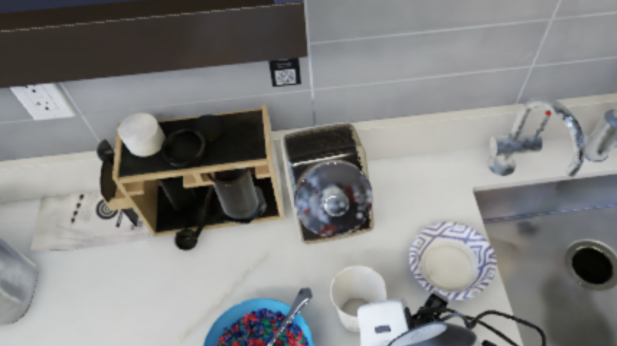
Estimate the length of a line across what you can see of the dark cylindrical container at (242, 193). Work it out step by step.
Physical size ≈ 8.8 cm
Edge pixels: (216, 201), (260, 188)
Apparent size = sqrt((260 - 216)^2 + (201 - 188)^2) = 46 px
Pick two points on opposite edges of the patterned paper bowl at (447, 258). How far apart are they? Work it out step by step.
Physical size ≈ 14.9 cm
Edge pixels: (422, 230), (482, 291)
Apparent size = sqrt((482 - 422)^2 + (291 - 230)^2) = 86 px
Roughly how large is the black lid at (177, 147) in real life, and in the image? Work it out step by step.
Physical size ≈ 7.2 cm
Edge pixels: (161, 147), (204, 147)
Apparent size = 204 - 161 = 43 px
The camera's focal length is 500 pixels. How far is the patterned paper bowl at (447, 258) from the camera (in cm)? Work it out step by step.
Distance from the camera = focal length * physical size / apparent size = 500 * 14.9 / 86 = 86.6 cm
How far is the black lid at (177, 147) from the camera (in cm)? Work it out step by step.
Distance from the camera = focal length * physical size / apparent size = 500 * 7.2 / 43 = 83.7 cm
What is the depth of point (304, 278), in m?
0.911
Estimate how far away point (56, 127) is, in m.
0.877
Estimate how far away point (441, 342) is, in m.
0.498
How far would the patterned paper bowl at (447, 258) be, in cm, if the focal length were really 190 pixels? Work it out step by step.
Distance from the camera = focal length * physical size / apparent size = 190 * 14.9 / 86 = 32.9 cm
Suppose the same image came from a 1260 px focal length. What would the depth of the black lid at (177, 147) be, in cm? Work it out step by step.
Distance from the camera = focal length * physical size / apparent size = 1260 * 7.2 / 43 = 211.0 cm
